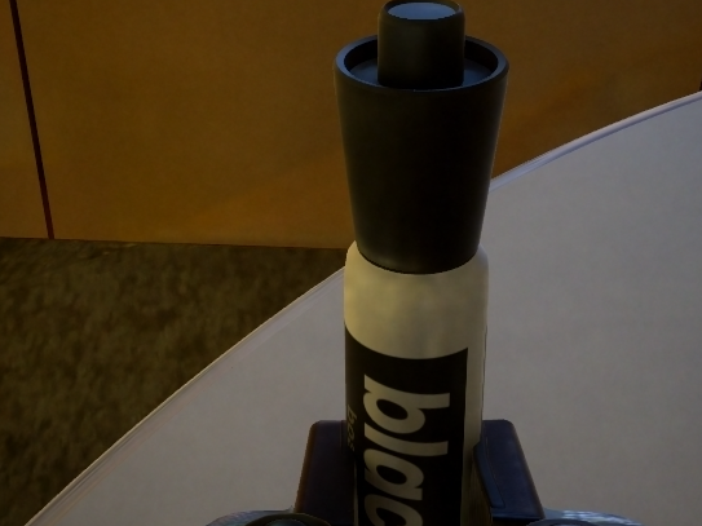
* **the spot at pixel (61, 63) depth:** 1.4 m
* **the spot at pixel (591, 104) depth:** 1.4 m
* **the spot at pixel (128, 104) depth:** 1.5 m
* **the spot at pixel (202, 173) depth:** 1.5 m
